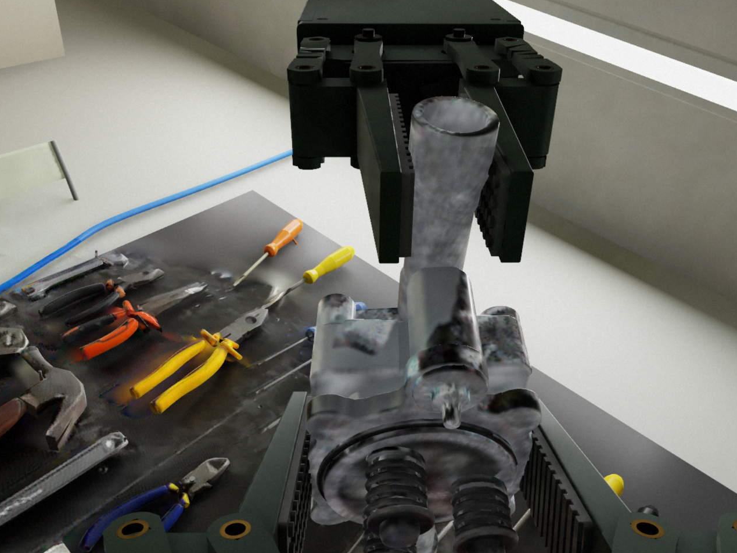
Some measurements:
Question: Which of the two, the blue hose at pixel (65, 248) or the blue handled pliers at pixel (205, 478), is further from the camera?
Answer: The blue hose

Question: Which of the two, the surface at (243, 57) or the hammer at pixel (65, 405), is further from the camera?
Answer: The surface at (243, 57)

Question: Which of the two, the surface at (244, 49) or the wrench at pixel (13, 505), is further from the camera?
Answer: The surface at (244, 49)

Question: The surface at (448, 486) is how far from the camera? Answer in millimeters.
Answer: Approximately 178mm

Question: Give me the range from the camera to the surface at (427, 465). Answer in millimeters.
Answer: Approximately 169mm

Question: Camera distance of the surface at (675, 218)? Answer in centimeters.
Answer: Approximately 99.7cm

